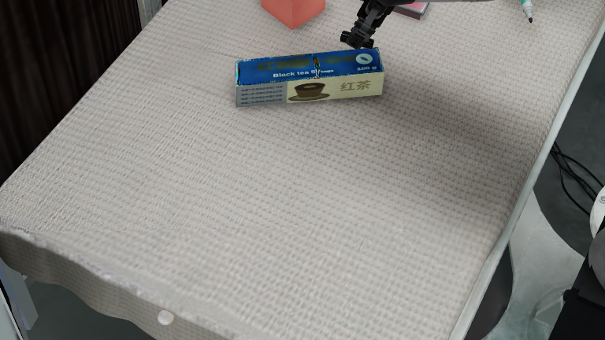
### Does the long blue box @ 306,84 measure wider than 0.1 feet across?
Yes.

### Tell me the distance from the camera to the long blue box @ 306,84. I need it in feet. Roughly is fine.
Roughly 4 feet.

